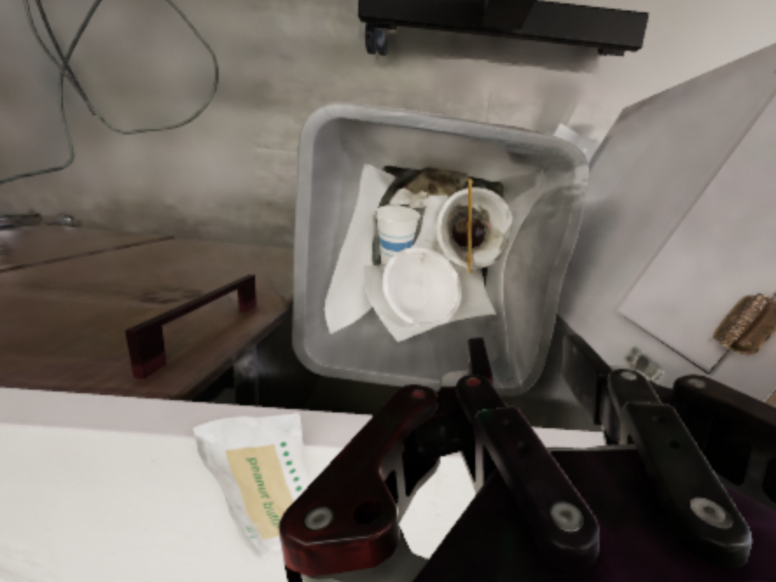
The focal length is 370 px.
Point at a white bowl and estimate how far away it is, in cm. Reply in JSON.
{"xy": [406, 287], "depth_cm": 73.4}
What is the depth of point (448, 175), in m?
0.733
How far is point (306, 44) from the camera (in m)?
0.936
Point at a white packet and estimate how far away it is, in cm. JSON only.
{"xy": [270, 446], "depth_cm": 23.1}
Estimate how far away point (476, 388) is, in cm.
11.8
